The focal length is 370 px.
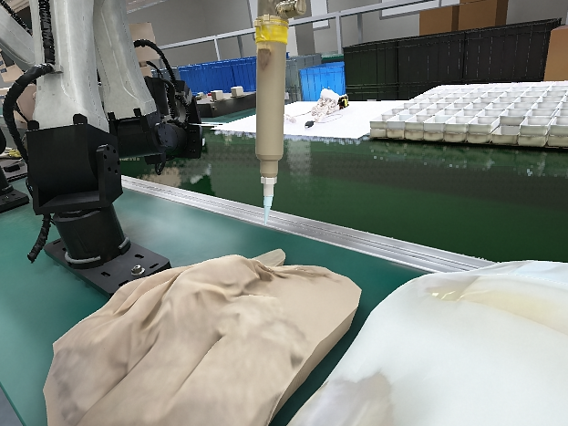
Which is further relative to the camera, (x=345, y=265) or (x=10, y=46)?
(x=10, y=46)

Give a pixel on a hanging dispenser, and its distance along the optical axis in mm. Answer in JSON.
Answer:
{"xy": [269, 134], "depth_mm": 320}

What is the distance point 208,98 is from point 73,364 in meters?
1.296

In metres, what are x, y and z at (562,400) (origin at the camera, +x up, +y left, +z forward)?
(-0.081, -0.120, 0.159)

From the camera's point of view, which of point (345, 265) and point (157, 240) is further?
point (157, 240)

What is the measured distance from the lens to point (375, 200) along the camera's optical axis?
0.518 meters

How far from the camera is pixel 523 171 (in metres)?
0.537

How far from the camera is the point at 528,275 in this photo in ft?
0.807

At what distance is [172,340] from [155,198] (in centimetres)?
42.8

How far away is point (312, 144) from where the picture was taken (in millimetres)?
830

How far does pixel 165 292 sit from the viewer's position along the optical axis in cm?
28.0

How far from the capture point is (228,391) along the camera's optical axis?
0.220 meters

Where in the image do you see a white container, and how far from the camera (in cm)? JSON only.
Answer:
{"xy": [543, 127], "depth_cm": 58.5}

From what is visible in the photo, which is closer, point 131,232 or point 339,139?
point 131,232

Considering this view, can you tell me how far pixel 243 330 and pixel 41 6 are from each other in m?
0.396

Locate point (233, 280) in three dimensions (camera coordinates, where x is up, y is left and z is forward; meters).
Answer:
(-0.052, 0.039, 0.287)

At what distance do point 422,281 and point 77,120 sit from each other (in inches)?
14.50

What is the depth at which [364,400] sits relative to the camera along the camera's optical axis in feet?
0.670

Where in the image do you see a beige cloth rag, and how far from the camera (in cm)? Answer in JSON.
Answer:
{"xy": [185, 364], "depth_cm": 23.6}

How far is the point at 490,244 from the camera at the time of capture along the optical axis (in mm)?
382
